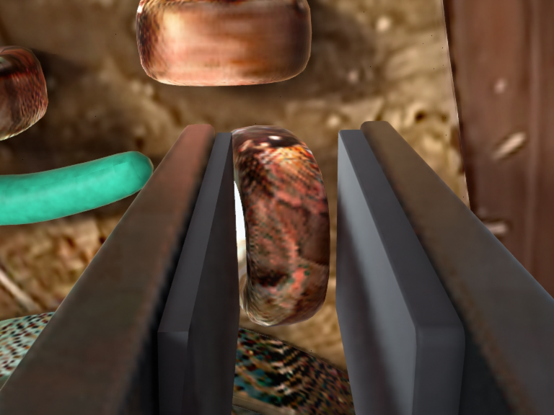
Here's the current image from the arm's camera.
Only counting the approach direction, the teal handled needle nose pliers is forward of the fingertip plane by 1.0 inches.
Relative to the end effector, the teal handled needle nose pliers falls on the left.
